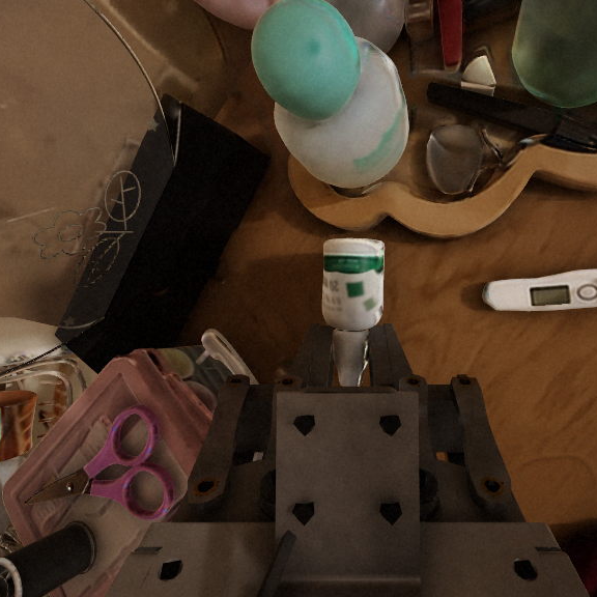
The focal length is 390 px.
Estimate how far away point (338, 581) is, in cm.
7.2
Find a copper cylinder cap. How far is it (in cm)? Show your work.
Location: (7, 426)
Opposite edges: (3, 391), (3, 461)
Span in pixels = 461 - 391 = 70 px
Real span ≈ 4.6 cm
Depth = focal length · real span / span in pixels = 390 · 4.6 / 70 = 25.6 cm
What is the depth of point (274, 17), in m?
0.115
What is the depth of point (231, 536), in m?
0.083
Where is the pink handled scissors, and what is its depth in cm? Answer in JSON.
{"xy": [121, 491], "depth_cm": 18.1}
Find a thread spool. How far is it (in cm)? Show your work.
Location: (64, 549)
Opposite edges: (27, 545), (50, 591)
Span in pixels = √((50 - 27)² + (591 - 545)²) = 51 px
Real span ≈ 2.2 cm
Depth = focal length · real span / span in pixels = 390 · 2.2 / 51 = 16.8 cm
